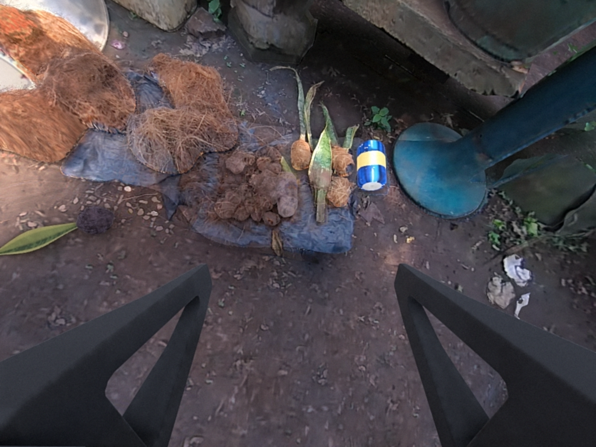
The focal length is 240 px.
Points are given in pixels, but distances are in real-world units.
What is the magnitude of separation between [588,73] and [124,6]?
3.144ft

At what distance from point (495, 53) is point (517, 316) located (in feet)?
1.931

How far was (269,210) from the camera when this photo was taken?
518 mm

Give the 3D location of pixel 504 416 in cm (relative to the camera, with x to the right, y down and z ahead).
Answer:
(4.9, 4.5, 5.7)

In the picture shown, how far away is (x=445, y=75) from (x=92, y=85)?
0.932m

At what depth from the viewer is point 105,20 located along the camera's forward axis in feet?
1.912

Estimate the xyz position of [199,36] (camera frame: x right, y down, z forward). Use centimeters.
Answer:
(-25.5, -48.4, 62.8)

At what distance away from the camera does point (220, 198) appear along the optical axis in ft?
1.654

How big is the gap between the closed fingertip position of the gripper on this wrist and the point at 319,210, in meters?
0.438

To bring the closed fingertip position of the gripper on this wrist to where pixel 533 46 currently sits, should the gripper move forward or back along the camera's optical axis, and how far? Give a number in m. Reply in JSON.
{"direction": "forward", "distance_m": 0.251}

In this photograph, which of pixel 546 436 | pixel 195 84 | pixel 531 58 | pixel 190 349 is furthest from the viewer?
pixel 195 84

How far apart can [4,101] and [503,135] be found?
34.92 inches

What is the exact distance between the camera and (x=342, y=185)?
1.801ft

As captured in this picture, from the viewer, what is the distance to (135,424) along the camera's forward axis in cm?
8.0

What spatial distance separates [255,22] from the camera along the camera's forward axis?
564 millimetres

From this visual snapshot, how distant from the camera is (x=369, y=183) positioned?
0.556 m

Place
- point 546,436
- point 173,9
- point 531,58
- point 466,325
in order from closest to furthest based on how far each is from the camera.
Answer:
point 546,436, point 466,325, point 531,58, point 173,9

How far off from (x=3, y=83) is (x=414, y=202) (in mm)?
902

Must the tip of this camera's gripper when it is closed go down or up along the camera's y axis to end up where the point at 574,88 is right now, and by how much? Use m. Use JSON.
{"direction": "up", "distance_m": 0.232}

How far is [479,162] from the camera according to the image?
0.547 metres

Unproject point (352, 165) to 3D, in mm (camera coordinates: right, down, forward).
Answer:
(126, -136, 564)

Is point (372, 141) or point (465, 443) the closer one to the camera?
point (465, 443)

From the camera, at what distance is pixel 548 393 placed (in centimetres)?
4.7

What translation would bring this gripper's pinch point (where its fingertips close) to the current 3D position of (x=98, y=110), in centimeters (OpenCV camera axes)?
(-37.9, -23.7, 34.3)

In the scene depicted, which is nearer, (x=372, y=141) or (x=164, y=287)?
(x=164, y=287)

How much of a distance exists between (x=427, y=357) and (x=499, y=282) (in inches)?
27.50

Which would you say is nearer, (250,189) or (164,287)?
(164,287)
